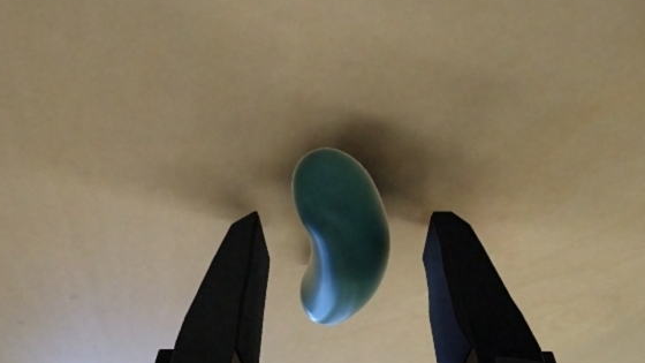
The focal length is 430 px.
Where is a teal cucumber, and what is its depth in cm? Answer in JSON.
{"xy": [340, 274], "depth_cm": 11.1}
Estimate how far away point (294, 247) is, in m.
0.148
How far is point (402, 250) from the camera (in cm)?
15.0
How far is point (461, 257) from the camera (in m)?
0.105
